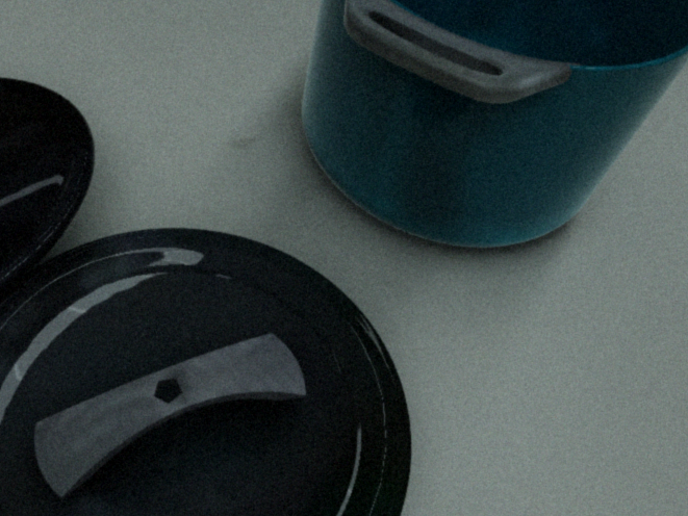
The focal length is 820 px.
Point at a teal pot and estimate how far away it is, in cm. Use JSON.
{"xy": [460, 75], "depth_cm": 19.4}
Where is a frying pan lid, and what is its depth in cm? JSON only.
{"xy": [225, 445], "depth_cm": 19.3}
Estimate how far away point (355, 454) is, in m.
0.190
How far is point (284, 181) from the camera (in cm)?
28.4
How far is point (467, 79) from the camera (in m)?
0.193
